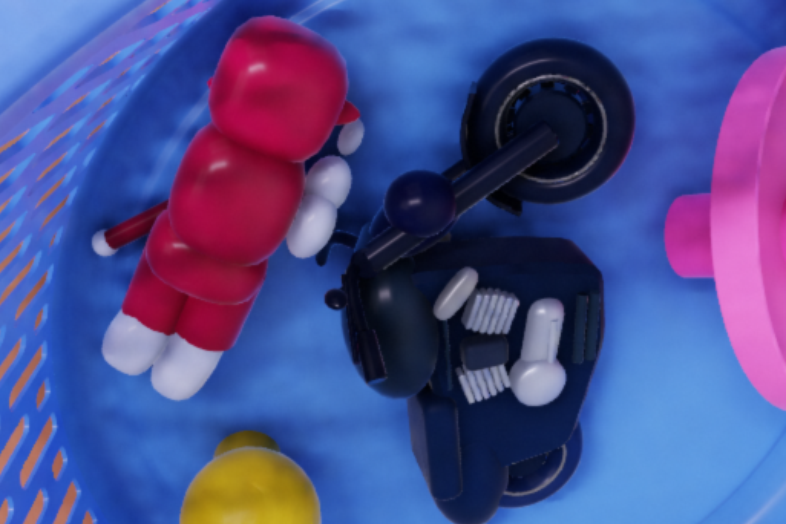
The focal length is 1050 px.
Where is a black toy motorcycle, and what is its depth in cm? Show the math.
Pixel: (500, 431)
Endpoints: (430, 493), (495, 58)
Span in pixels = √((495 - 430)² + (493 - 58)²) = 440 px
Physical span ≈ 17.8 cm
Distance = focal length · physical span / span in pixels = 1050 · 17.8 / 440 = 42.5 cm
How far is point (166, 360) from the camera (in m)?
0.408
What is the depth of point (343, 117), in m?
0.366
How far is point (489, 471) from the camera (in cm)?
44.3
